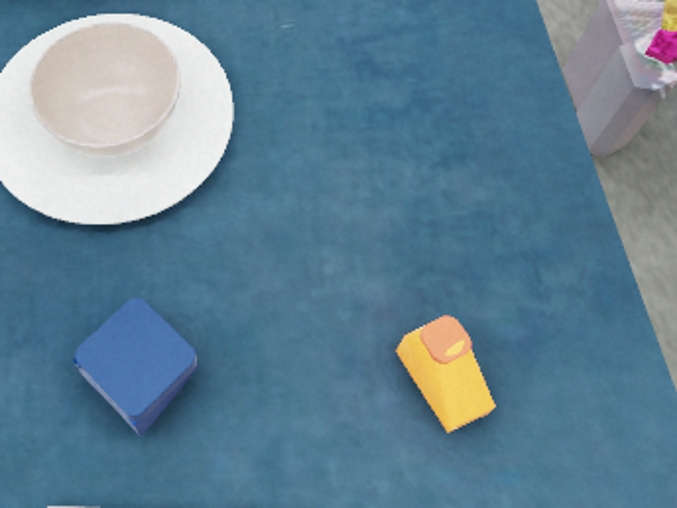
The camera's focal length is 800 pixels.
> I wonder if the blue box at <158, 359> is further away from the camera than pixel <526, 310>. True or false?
False.
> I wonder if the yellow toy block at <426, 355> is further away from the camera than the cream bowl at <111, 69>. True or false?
False.
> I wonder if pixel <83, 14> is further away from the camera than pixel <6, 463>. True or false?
True.
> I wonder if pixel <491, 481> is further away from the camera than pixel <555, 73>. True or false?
False.
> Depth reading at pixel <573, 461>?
It's 58.2 centimetres away.
